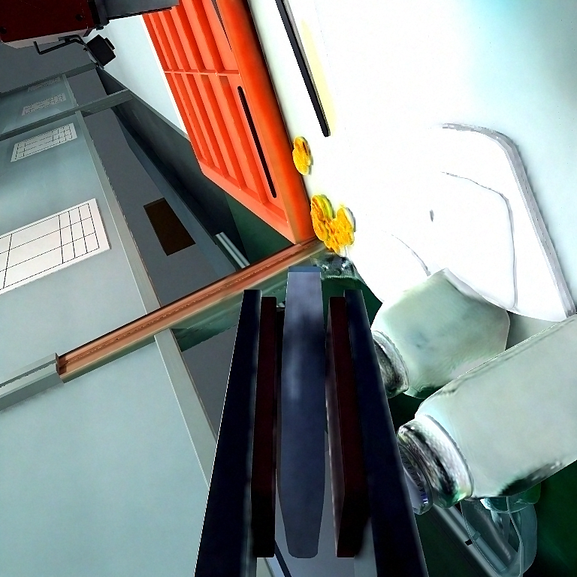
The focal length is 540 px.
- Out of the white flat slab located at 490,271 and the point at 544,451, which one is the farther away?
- The white flat slab located at 490,271
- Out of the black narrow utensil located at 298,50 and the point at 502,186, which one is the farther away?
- The black narrow utensil located at 298,50
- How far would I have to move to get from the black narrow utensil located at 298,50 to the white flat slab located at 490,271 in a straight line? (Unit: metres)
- 0.263 metres
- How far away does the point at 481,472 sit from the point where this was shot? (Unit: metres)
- 0.252 metres
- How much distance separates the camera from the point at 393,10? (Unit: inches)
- 12.8 inches
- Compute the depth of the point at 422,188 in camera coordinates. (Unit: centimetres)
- 36.5 centimetres
